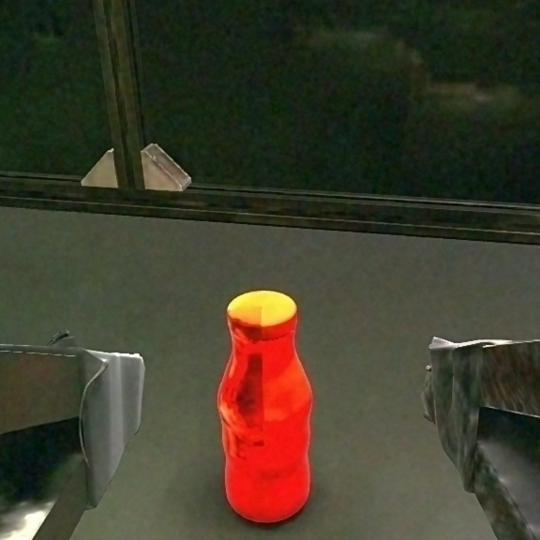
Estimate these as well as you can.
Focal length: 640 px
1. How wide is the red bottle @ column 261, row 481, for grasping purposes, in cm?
Approximately 2.7 cm.
